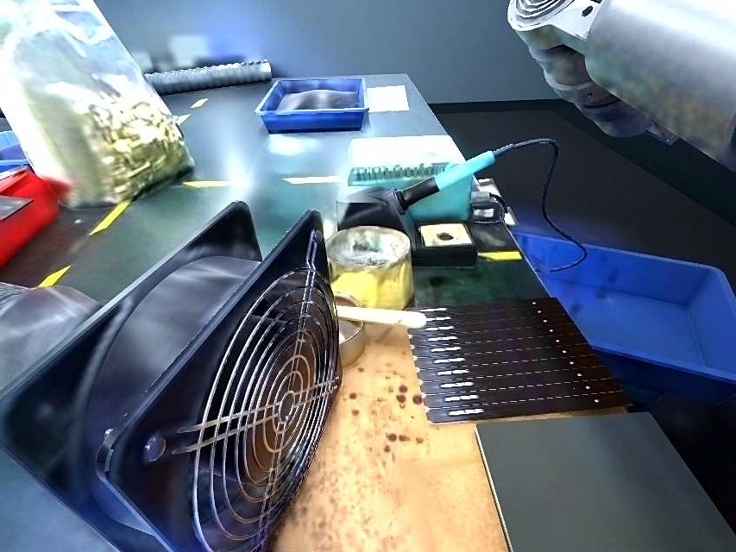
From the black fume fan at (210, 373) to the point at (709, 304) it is 928 mm.
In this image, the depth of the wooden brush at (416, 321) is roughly 342 mm.
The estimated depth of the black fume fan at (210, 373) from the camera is 160 mm.
